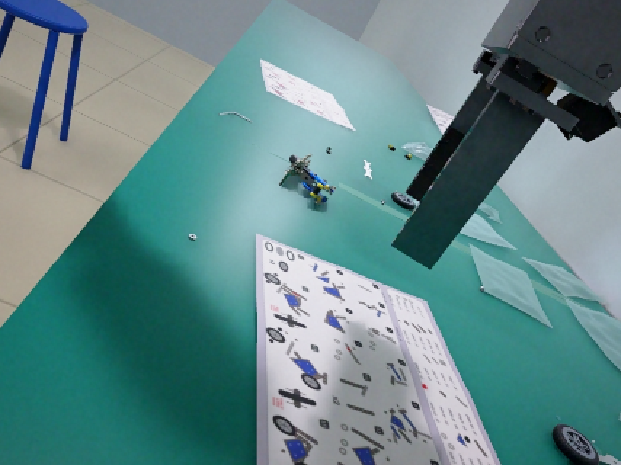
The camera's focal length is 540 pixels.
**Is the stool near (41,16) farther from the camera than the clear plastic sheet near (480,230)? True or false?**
True.

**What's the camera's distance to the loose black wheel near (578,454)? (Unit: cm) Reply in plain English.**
Along the camera's viewing axis, the loose black wheel near (578,454) is 38.5 centimeters out.

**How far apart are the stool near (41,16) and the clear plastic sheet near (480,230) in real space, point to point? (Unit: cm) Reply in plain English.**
The actual distance between the stool near (41,16) and the clear plastic sheet near (480,230) is close to 141.4 centimeters.

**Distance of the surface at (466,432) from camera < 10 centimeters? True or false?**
False.

